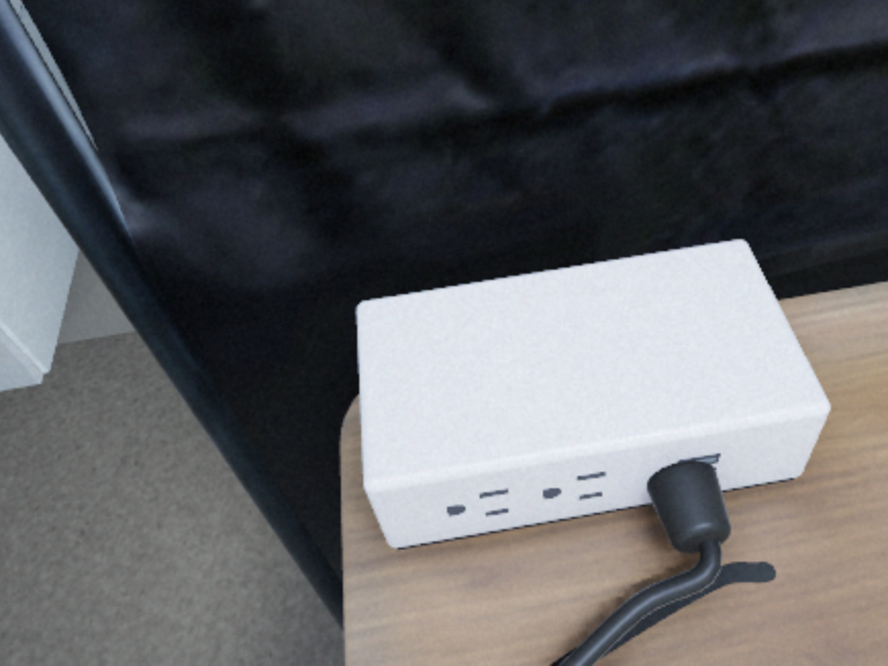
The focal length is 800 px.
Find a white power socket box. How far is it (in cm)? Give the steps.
Location: (472, 438)
Endpoints: (369, 500), (822, 426)
Apparent size = √((822 − 369)² + (500 − 426)²) = 459 px
True size ≈ 13.6 cm
Depth = focal length × true size ÷ apparent size = 800 × 13.6 ÷ 459 = 23.7 cm
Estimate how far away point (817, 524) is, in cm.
25.7
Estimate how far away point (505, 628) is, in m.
0.244
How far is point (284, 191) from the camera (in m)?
0.285
